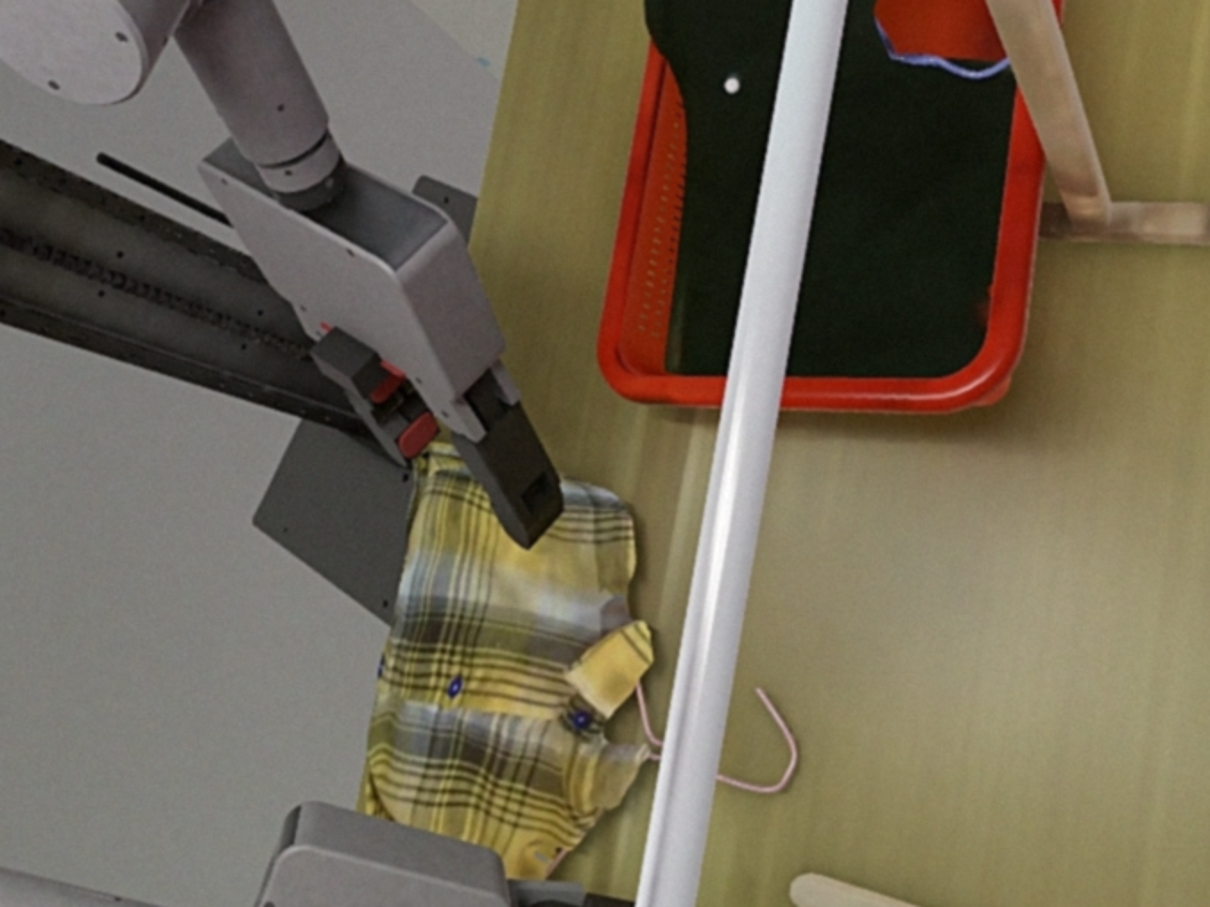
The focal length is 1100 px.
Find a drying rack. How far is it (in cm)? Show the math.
Position in the image: (705, 692)
Opposite edges: (713, 454), (768, 463)
Size in pixels = sqrt((768 - 713)^2 + (463 - 454)^2) = 56 px
Real size ≈ 1.4 cm
Depth = focal length * real size / size in pixels = 1100 * 1.4 / 56 = 27.5 cm
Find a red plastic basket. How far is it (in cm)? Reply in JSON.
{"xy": [631, 375], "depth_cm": 69.8}
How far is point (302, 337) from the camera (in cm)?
121.4
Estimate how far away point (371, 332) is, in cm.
62.7
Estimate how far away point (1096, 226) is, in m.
0.660
